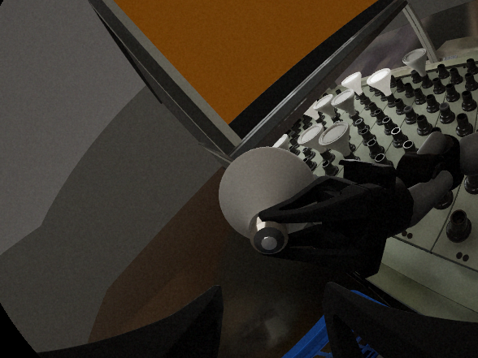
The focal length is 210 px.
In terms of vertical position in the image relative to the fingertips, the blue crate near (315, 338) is further down.
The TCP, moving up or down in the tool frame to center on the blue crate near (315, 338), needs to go 22.3 centimetres down.
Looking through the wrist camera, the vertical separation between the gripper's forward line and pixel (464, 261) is 14.5 centimetres down.
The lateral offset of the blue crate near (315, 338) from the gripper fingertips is 7.6 centimetres to the right.
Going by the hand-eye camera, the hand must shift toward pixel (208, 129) up.
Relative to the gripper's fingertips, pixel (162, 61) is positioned 20.2 centimetres to the left, 23.0 centimetres up and 30.0 centimetres forward.
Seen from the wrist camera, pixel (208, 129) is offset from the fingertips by 10.8 centimetres to the left.
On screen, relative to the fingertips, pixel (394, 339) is lower.
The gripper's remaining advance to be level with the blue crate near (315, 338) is 12.7 centimetres.
